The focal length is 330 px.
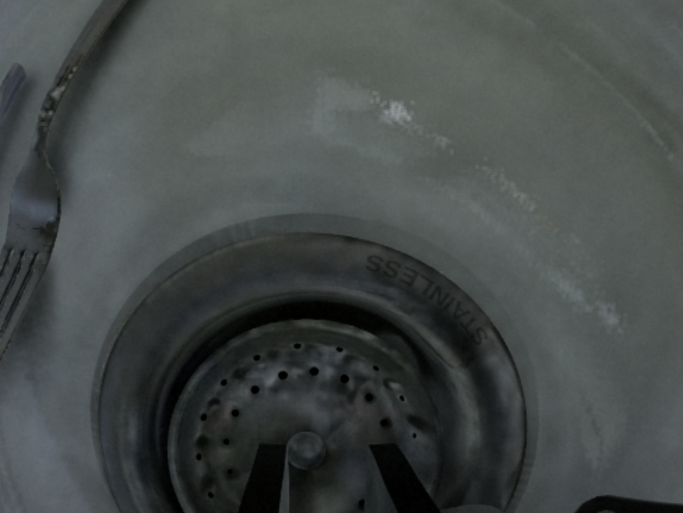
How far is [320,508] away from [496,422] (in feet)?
0.201

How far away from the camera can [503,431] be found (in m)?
0.069

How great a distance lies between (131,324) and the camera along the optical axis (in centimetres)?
7.2

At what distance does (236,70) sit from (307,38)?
0.075 ft

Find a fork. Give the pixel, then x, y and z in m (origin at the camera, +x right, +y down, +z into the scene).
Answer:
(30, 214), at (-0.093, -0.012, 0.068)

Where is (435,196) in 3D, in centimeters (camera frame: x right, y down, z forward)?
(2.2, -1.4, 7.6)

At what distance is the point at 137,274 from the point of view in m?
0.073

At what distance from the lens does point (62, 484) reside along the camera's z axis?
5.7 cm

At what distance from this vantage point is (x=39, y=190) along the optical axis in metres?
0.067

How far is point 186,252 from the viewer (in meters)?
0.076

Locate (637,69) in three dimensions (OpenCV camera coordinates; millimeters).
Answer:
(106, -63, 70)

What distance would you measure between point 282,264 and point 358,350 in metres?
0.041

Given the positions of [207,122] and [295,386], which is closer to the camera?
[207,122]

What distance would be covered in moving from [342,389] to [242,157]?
0.078m

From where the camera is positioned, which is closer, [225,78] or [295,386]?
[225,78]

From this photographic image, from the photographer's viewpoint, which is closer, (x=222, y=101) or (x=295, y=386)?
(x=222, y=101)

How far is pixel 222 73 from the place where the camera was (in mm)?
78

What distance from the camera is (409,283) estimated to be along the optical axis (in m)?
0.077
